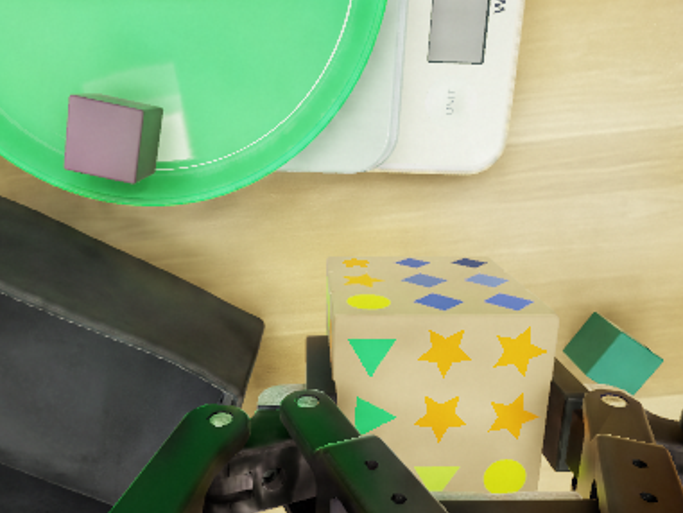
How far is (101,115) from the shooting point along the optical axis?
0.178 meters

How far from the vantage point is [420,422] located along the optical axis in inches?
5.52

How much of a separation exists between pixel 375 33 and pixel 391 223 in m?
0.089

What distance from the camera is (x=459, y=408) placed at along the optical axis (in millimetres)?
140

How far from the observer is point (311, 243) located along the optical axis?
25.3cm

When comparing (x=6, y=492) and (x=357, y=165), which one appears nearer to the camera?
(x=357, y=165)

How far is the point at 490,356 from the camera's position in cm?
13.7

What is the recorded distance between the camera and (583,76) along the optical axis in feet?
0.788

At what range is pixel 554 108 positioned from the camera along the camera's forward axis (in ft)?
0.798

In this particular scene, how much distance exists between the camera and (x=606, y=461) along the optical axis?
9.5 centimetres

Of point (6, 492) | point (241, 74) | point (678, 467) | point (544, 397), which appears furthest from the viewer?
point (6, 492)

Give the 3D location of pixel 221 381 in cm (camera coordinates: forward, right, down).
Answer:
(19.5, -4.4, 4.5)

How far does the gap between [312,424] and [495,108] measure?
16.2 centimetres

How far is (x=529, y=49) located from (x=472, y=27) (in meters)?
0.036

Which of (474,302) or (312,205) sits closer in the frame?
(474,302)

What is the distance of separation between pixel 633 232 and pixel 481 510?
210 mm

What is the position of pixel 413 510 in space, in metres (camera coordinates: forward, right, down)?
(0.081, 0.011, 0.038)

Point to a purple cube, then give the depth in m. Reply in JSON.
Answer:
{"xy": [110, 151], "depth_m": 0.182}
